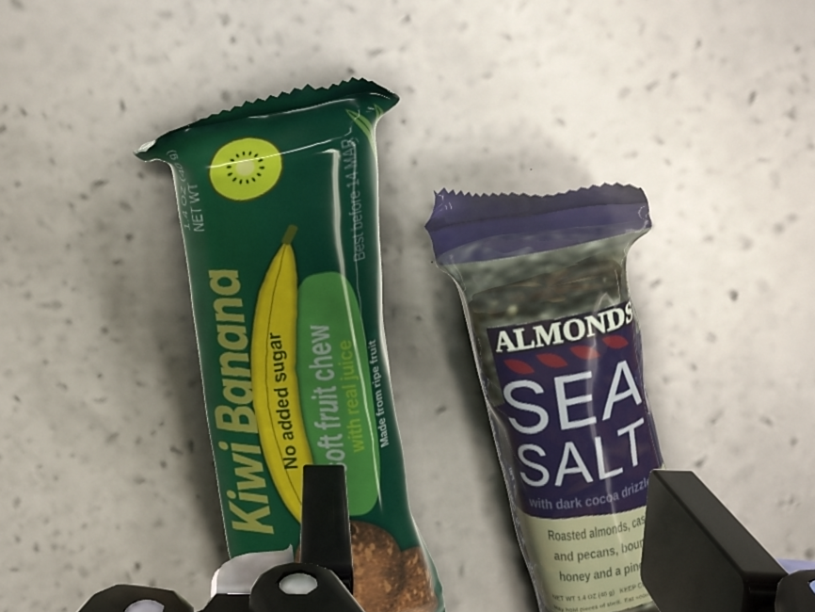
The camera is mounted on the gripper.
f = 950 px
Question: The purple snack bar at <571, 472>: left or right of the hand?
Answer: Right

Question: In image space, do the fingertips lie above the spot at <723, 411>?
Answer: No

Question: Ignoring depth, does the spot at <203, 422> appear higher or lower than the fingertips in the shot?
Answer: Higher

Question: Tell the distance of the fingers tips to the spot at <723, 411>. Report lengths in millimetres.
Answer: 83 millimetres

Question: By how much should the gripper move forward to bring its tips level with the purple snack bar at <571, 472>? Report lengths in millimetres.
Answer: 35 millimetres

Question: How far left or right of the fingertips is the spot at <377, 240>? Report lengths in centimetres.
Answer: 1.7 centimetres to the left

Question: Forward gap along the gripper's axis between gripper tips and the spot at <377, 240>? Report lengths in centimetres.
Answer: 4.2 centimetres

